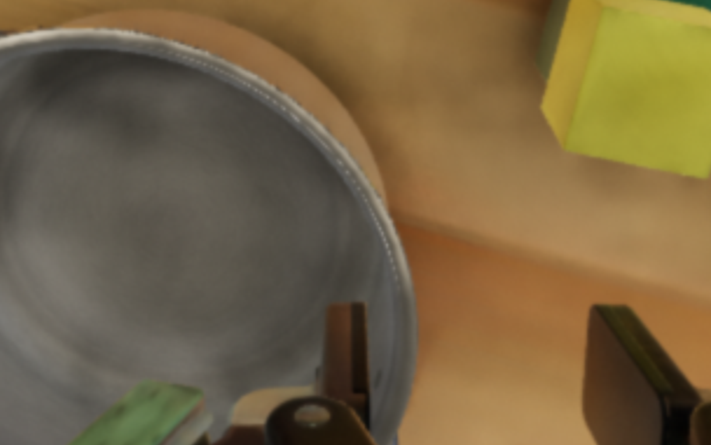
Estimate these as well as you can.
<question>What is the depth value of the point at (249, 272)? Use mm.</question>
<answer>Approximately 264 mm</answer>
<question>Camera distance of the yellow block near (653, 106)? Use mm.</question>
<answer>Approximately 183 mm</answer>
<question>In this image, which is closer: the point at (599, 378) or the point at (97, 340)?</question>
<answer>The point at (599, 378)</answer>
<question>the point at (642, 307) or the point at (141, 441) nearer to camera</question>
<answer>The point at (141, 441)</answer>
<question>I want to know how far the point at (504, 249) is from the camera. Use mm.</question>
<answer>Approximately 261 mm</answer>
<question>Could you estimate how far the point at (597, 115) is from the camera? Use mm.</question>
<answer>Approximately 184 mm</answer>
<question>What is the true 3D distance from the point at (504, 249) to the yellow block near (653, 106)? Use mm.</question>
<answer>Approximately 84 mm</answer>
